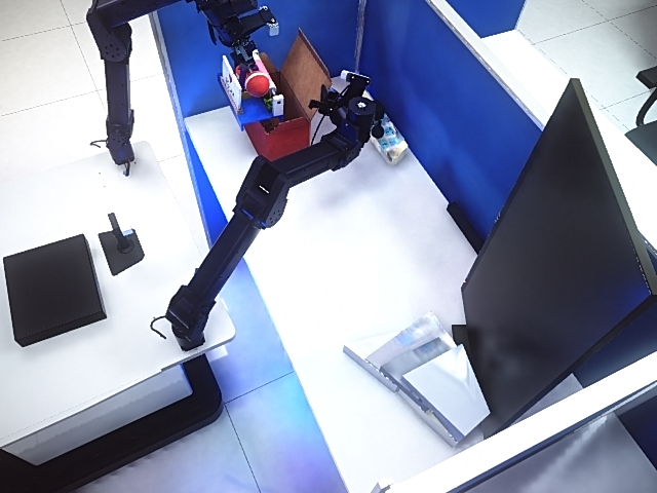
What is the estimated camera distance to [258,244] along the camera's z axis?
4.440ft

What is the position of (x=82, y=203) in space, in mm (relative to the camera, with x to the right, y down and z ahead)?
(-645, -112, 1388)

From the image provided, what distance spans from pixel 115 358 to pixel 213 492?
0.772 meters

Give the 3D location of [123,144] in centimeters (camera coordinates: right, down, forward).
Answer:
(-54.9, -27.4, 141.7)

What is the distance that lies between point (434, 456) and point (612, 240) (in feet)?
2.071

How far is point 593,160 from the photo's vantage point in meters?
0.707

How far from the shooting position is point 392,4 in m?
1.407

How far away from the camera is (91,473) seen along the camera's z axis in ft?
5.280

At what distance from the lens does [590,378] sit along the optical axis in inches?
45.79

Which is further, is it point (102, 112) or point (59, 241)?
point (102, 112)

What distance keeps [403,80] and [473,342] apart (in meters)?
0.758

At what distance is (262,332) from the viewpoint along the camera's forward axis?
6.614ft

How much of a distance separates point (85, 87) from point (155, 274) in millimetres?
1862

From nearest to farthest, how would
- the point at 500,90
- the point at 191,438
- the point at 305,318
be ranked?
1. the point at 500,90
2. the point at 305,318
3. the point at 191,438

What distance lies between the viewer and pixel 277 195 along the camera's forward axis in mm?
1014

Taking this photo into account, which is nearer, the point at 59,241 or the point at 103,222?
the point at 59,241

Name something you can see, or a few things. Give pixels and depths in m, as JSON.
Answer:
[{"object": "blue stand", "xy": [261, 82], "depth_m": 1.241}, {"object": "upright monitor", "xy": [517, 292], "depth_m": 0.944}, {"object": "long black bar", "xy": [453, 207], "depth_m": 1.425}]

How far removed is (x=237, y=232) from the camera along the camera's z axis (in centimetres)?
105.1
